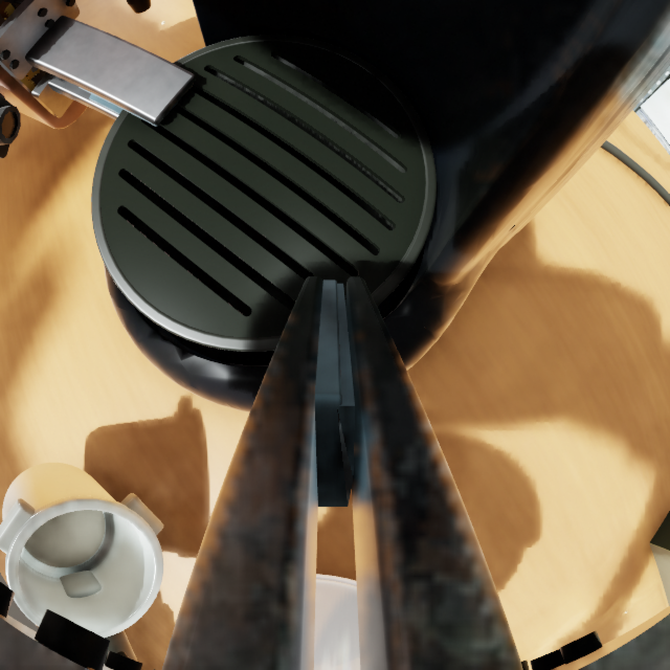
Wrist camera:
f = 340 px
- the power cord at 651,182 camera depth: 14.6 centimeters
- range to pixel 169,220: 9.4 centimeters
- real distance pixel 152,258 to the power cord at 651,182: 29.9 centimeters
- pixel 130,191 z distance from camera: 9.1 centimeters
